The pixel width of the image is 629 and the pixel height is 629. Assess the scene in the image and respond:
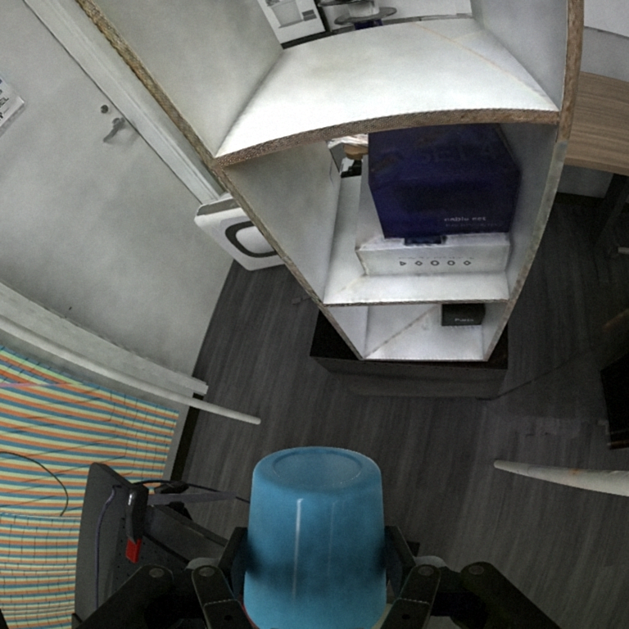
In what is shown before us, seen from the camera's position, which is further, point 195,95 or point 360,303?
point 360,303

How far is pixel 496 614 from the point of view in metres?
0.056

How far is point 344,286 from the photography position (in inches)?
19.87

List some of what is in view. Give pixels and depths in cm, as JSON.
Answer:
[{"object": "spool", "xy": [357, 11], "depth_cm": 65.2}, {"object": "white box", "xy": [493, 259], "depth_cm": 39.7}, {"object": "blue cup", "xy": [314, 514], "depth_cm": 10.1}]

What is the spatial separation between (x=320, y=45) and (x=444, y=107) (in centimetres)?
27.8

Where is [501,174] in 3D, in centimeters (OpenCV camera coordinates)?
(20.7, -15.4, 28.6)

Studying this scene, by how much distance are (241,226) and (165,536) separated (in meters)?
1.338

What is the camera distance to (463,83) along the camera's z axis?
0.190 meters

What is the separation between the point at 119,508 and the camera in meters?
0.366

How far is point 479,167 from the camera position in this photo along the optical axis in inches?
11.66

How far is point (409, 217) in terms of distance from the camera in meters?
0.380

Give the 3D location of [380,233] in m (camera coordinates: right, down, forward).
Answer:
(0.094, -0.115, 0.439)

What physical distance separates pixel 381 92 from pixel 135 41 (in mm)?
201

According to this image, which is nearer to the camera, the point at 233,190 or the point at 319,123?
the point at 319,123

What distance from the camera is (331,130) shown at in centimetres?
21.6

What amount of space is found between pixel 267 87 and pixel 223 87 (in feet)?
0.224

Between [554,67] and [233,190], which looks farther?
[233,190]

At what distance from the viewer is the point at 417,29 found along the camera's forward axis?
27.6 cm
